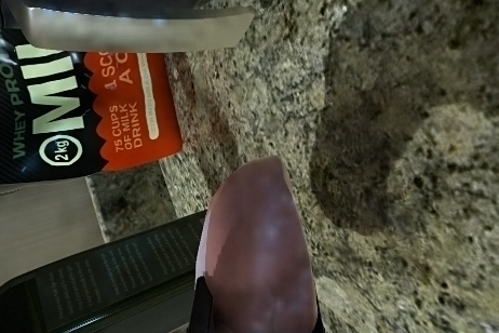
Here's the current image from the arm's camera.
How far must the end effector travel sideways and vertically to aim directly at the dark green bottle @ (49, 317)? (Unit: centimeters)
=> left by 14.3; down by 10.9
What advance is still needed to bring the fingertips level with the dark green bottle @ (49, 317)? (Unit: centimeters) Leave out the unit.
=> 8.5
